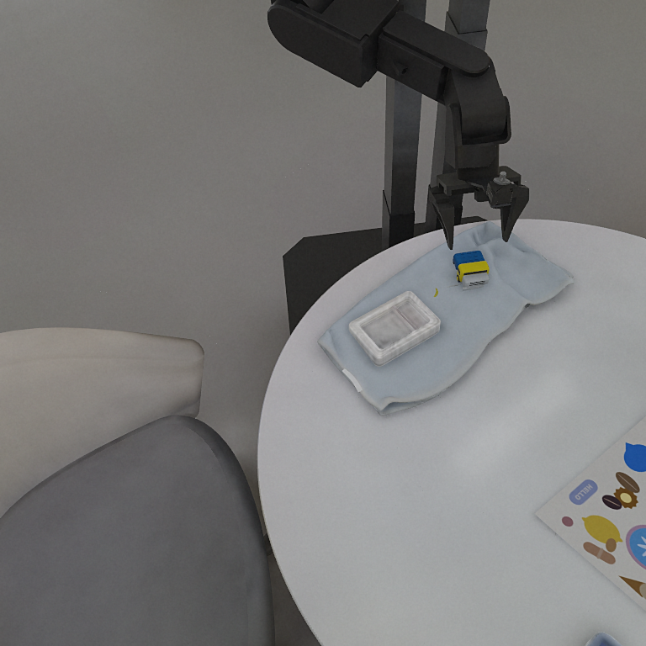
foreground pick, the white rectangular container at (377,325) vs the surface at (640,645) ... the surface at (640,645)
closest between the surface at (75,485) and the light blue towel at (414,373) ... the light blue towel at (414,373)
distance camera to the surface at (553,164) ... 218.3 cm
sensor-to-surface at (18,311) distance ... 190.7 cm
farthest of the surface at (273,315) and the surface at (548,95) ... the surface at (548,95)
